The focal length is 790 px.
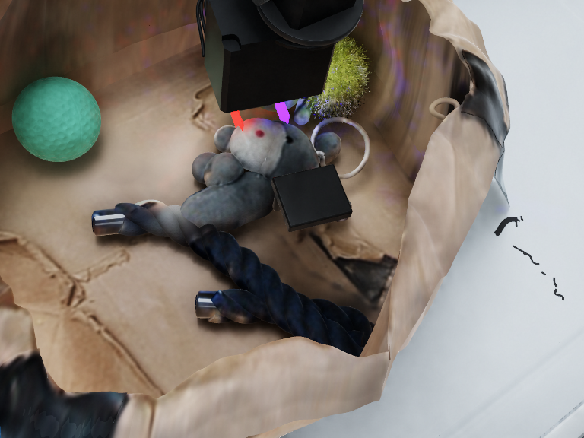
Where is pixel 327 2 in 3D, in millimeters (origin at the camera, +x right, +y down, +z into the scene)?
(12, -76, 278)

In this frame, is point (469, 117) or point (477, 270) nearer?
point (469, 117)

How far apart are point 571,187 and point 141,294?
24.4 cm

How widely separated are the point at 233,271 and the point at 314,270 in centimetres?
4.6

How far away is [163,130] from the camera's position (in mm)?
437

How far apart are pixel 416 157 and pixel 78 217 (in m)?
0.177

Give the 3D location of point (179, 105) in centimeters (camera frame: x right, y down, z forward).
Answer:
(-6.3, -6.4, 44.6)

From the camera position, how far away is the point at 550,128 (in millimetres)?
462

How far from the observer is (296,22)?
281 mm

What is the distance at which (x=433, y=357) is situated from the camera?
38.6cm

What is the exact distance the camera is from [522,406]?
377 millimetres

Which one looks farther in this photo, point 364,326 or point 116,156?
point 116,156

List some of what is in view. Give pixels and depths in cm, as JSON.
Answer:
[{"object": "gray plush animal", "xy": [231, 191], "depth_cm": 39.3}, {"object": "dark blue rope toy", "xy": [260, 290], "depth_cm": 37.5}, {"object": "green ball", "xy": [59, 128], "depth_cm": 39.0}]

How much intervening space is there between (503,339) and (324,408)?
14.6cm

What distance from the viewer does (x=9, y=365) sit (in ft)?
0.844

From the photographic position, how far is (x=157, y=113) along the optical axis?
1.450 ft

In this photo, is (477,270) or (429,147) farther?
(477,270)

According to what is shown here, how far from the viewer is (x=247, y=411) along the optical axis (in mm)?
273
